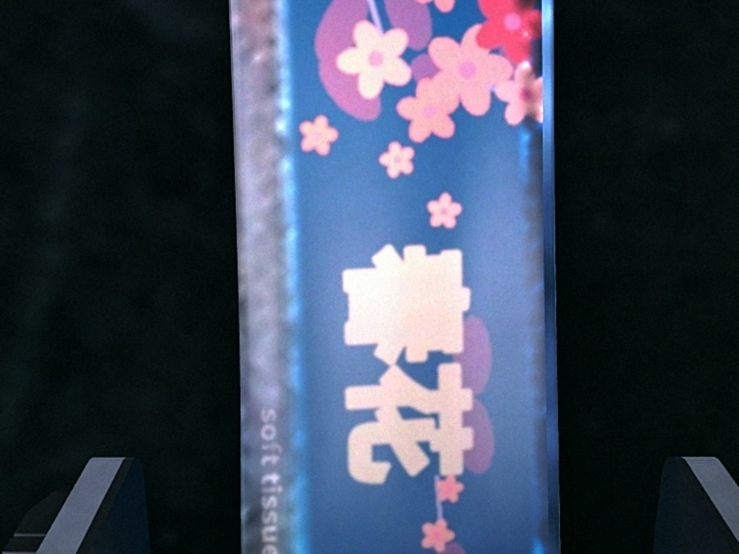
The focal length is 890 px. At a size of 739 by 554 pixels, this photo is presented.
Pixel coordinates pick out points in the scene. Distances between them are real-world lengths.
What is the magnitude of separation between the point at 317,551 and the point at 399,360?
32 mm

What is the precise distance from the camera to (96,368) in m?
0.17

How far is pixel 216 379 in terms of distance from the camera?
17.0 centimetres

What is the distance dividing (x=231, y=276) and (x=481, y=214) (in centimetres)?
5.6

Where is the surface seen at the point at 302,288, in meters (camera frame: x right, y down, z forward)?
(-0.010, 0.002, 0.133)

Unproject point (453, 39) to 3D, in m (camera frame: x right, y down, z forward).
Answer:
(0.013, -0.036, 0.135)

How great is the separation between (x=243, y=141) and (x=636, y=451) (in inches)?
3.80

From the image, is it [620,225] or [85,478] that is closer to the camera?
[85,478]

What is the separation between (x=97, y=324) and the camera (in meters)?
0.17

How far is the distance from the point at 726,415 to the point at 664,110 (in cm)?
6.0

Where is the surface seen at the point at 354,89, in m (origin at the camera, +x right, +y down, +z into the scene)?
(-0.002, -0.028, 0.133)

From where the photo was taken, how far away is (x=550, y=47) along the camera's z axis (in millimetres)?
136

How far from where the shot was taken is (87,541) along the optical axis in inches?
4.46

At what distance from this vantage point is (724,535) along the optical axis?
0.12 meters

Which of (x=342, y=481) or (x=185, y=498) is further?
(x=185, y=498)

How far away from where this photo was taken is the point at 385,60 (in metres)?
0.13

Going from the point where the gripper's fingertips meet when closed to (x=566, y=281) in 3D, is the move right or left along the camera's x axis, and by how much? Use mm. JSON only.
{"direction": "right", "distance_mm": 33}

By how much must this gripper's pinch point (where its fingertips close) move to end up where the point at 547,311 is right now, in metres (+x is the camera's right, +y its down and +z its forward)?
(0.022, -0.030, -0.007)

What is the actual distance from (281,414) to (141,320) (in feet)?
0.16

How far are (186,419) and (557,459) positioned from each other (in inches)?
2.83

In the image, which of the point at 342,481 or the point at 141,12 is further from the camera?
the point at 141,12

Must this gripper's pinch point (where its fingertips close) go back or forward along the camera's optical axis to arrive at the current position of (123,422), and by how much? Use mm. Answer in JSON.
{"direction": "forward", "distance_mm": 26}

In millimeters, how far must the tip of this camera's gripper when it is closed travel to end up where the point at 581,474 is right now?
45

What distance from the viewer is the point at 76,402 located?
0.557 feet

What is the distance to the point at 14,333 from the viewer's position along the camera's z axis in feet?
0.56
